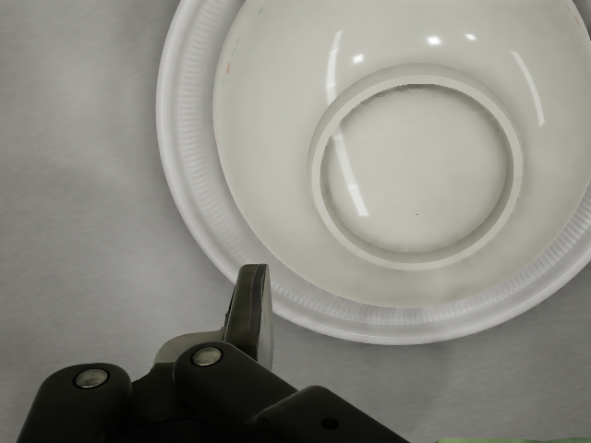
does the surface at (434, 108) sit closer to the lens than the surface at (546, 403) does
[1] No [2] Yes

[2] Yes

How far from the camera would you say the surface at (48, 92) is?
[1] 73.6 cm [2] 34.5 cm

[2] 34.5 cm

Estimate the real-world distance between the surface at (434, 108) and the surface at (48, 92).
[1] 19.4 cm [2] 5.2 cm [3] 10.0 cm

[1] 19.4 cm

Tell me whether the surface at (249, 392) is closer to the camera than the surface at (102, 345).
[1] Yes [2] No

[1] Yes

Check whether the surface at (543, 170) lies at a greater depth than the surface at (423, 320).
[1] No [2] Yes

[1] No

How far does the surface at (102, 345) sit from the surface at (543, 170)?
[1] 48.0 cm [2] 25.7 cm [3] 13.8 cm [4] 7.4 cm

[2] 25.7 cm

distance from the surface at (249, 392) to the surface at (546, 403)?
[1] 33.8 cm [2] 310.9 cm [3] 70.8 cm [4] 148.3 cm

[1] 33.8 cm

